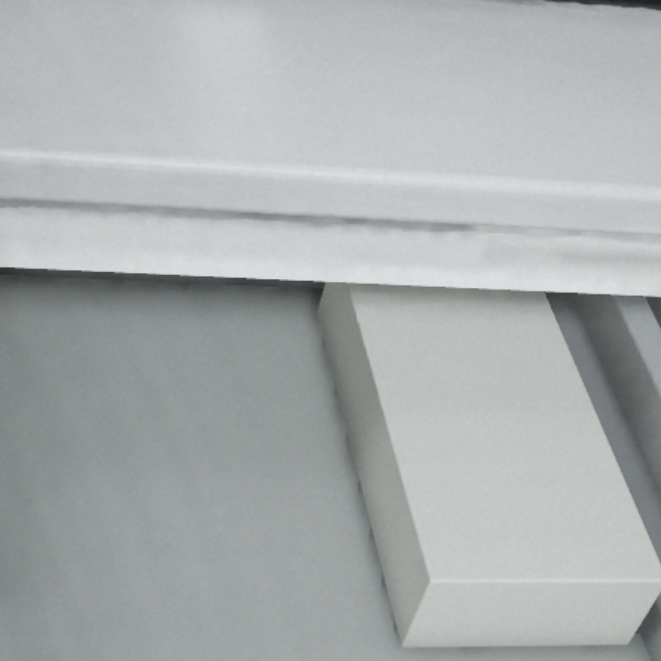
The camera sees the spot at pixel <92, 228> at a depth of 563 millimeters.
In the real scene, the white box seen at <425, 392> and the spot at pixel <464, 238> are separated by 100 millimeters, point to point.
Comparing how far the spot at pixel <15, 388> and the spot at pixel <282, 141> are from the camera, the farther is the spot at pixel <15, 388>.
